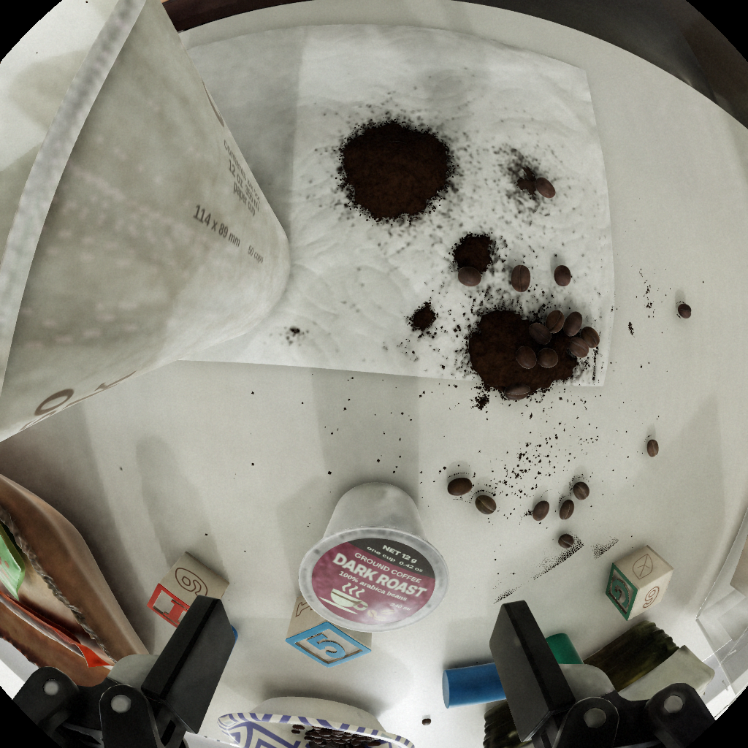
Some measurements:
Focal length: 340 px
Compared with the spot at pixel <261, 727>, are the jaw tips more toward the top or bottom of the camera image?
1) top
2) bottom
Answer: 1
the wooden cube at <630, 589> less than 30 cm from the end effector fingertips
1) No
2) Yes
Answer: 2
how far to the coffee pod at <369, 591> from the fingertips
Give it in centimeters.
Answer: 0.9 cm
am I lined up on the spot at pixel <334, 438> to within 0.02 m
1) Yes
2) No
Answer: 2
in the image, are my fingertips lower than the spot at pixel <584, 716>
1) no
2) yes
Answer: 1
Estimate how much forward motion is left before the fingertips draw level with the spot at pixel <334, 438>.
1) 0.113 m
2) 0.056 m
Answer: 2
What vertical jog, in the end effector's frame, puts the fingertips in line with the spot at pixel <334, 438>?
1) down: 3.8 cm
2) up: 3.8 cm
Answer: 2
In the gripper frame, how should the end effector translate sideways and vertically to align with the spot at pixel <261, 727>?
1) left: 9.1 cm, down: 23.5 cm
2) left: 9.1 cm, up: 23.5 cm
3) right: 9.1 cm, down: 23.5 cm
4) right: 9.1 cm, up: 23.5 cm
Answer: 1
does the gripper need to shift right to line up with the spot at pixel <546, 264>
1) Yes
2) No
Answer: 1
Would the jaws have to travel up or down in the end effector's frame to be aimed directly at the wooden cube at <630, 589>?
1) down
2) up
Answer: 1
